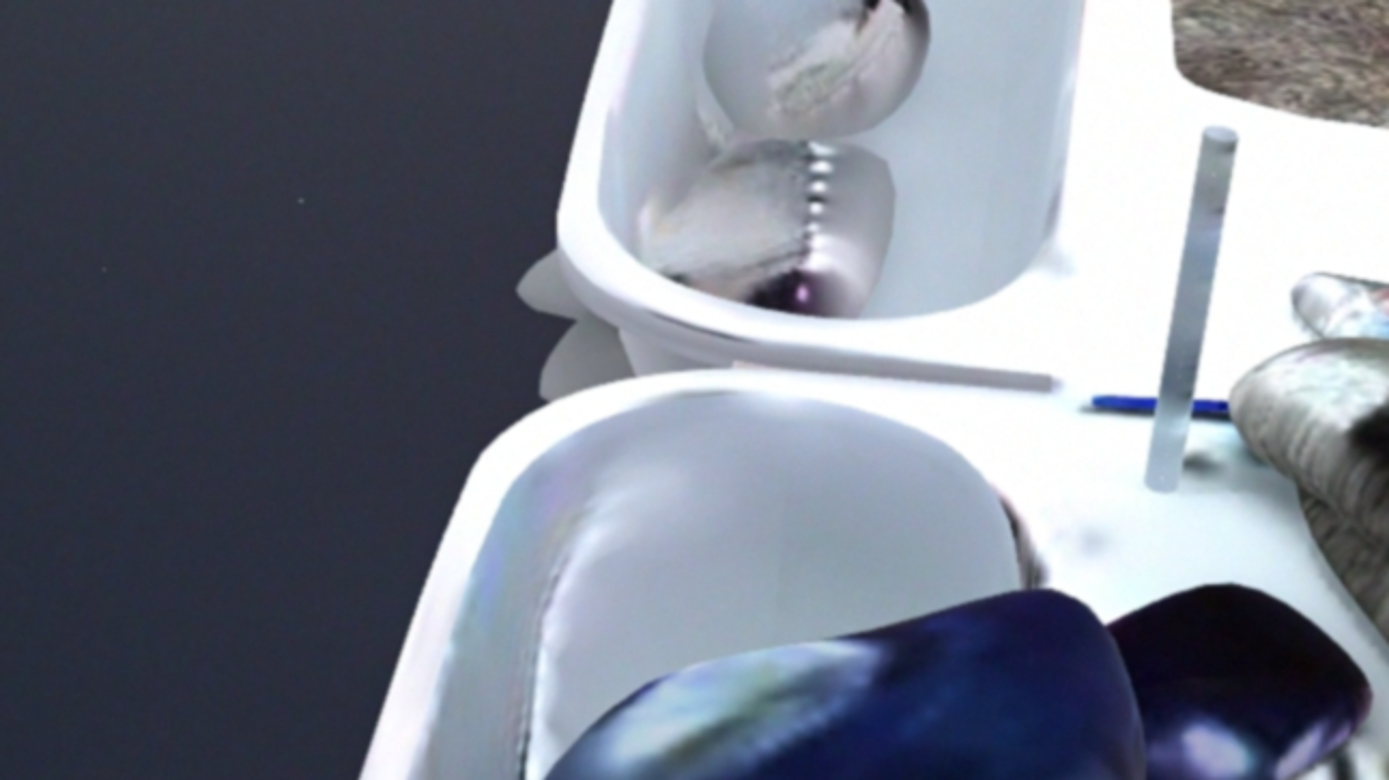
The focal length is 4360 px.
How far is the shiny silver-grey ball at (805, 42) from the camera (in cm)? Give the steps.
True size ≈ 14.8 cm
Edges: (705, 42), (928, 42)
Size in pixels = 928 - 705 = 223 px
Depth = focal length × true size / size in pixels = 4360 × 14.8 / 223 = 289.4 cm
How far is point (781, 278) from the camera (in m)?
2.545
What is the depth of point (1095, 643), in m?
1.951
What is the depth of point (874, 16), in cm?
276.9
